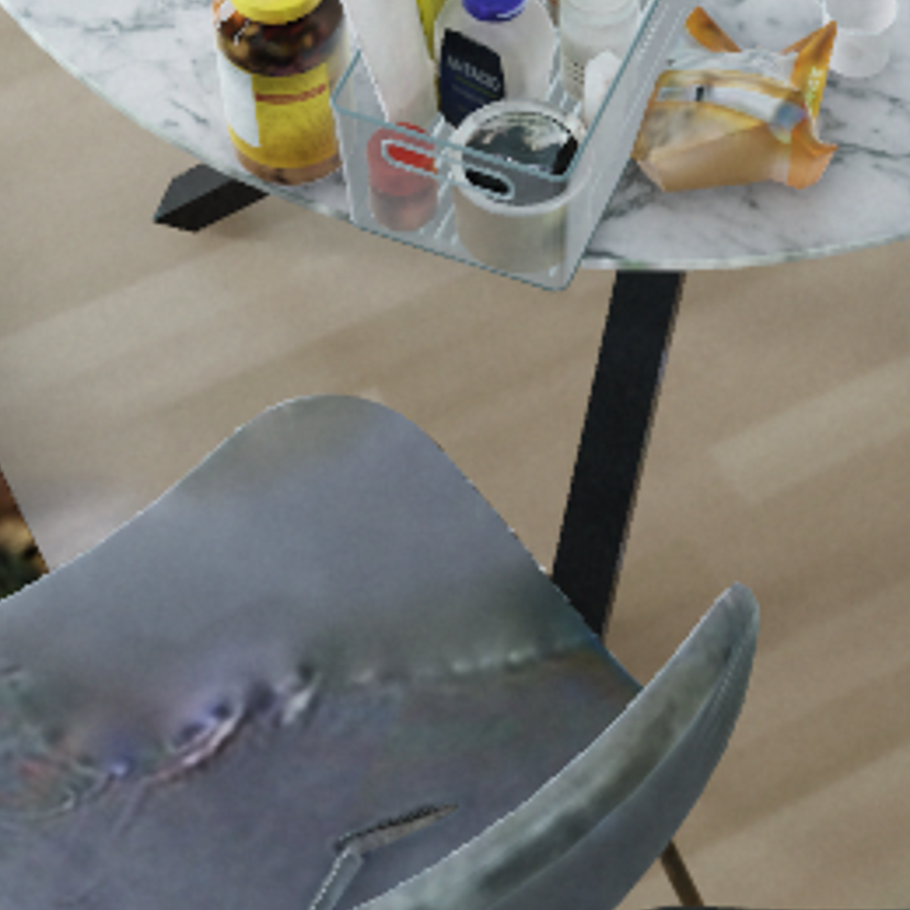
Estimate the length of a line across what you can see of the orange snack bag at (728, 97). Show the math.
Actual size ≈ 10.9 cm
Opposite edges: (647, 100), (821, 95)
Apparent size = √((821 − 647)² + (100 − 95)²) = 174 px
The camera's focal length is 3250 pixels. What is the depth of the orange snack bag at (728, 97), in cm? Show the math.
Distance from the camera = focal length × actual size ÷ apparent size = 3250 × 10.9 ÷ 174 = 203.6 cm
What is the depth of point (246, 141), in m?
1.95
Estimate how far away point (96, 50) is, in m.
2.04
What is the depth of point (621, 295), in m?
2.55
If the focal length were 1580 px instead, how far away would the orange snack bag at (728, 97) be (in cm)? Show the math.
Distance from the camera = focal length × actual size ÷ apparent size = 1580 × 10.9 ÷ 174 = 99.0 cm
